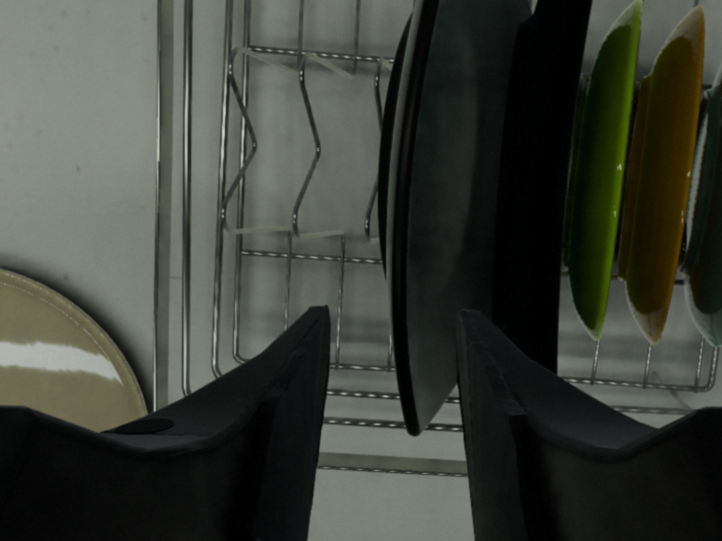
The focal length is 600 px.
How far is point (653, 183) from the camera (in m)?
0.225
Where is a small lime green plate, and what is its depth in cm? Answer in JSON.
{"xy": [590, 205], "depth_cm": 22.1}
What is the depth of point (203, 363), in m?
0.367
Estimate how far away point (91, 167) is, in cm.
34.8
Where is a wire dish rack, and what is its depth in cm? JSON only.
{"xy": [287, 255], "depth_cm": 32.9}
